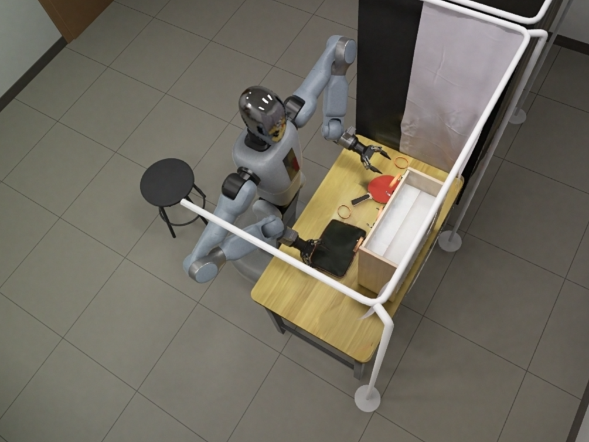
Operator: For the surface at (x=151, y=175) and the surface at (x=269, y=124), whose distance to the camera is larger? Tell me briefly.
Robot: The more distant is the surface at (x=151, y=175).
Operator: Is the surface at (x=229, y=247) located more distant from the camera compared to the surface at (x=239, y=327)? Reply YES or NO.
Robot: NO
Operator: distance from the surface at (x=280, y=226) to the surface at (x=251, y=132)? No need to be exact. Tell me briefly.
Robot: Estimated: 43 centimeters.
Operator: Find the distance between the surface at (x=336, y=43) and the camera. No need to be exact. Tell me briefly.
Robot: Its depth is about 206 centimeters.
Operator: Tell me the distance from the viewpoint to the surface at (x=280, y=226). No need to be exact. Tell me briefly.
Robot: That's 206 centimeters.
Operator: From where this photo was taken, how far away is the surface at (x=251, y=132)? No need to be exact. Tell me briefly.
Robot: 184 centimeters, roughly.
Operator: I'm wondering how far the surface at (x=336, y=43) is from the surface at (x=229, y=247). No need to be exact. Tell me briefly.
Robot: They're about 95 centimeters apart.
